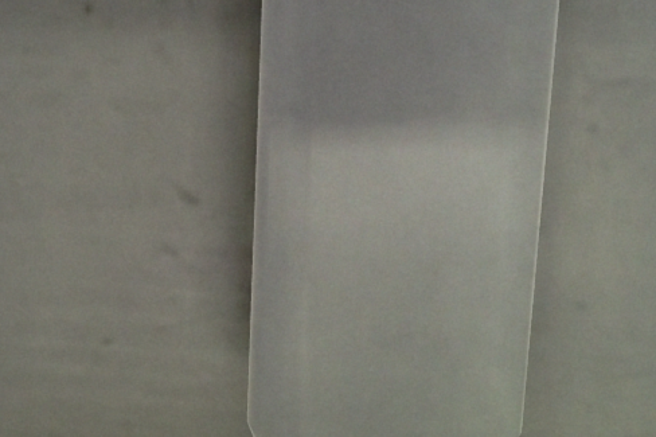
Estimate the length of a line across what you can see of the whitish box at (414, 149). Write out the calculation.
Real size ~ 3.9 cm
Edge pixels: (256, 143), (545, 154)
Size in pixels = sqrt((545 - 256)**2 + (154 - 143)**2) = 289 px
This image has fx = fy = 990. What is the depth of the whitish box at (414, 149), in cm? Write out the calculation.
Depth = focal length * real size / size in pixels = 990 * 3.9 / 289 = 13.4 cm
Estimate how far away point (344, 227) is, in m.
0.132
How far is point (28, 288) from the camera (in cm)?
16.8
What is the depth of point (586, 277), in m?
0.168
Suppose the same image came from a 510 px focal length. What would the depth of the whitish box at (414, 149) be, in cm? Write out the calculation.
Depth = focal length * real size / size in pixels = 510 * 3.9 / 289 = 6.9 cm
